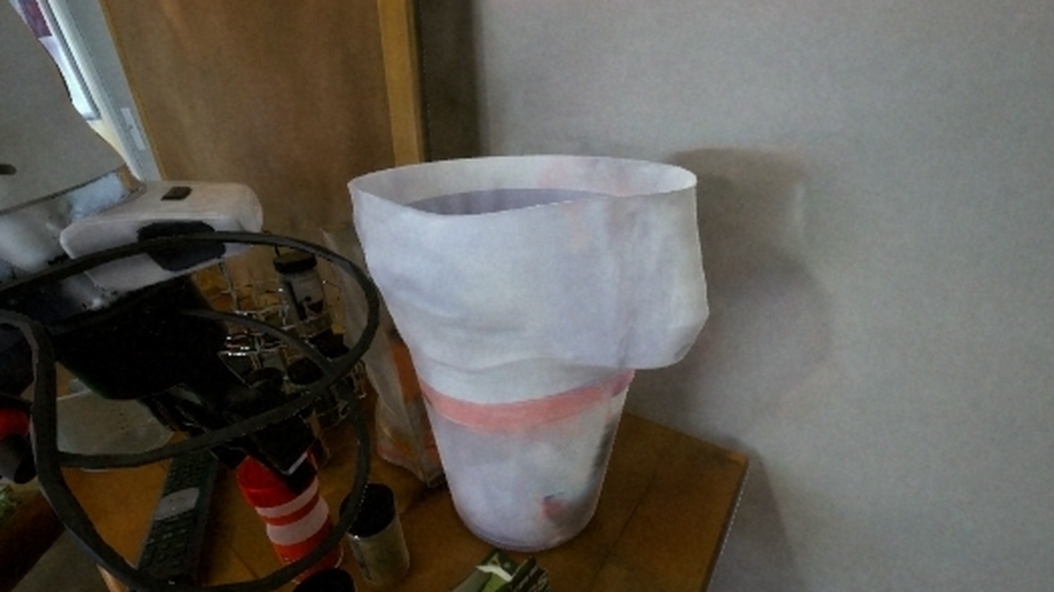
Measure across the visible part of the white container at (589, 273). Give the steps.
Physical size: about 18.5 cm
Opposite edges: (385, 304), (702, 272)
Apparent size = sqrt((702 - 385)^2 + (304 - 272)^2) = 319 px
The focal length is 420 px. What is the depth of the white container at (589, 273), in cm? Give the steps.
Depth = focal length * physical size / apparent size = 420 * 18.5 / 319 = 24.4 cm
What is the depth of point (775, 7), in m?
0.346
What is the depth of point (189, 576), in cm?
37.4
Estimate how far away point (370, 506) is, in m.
0.347
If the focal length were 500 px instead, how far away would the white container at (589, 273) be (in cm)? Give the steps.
Depth = focal length * physical size / apparent size = 500 * 18.5 / 319 = 29.0 cm
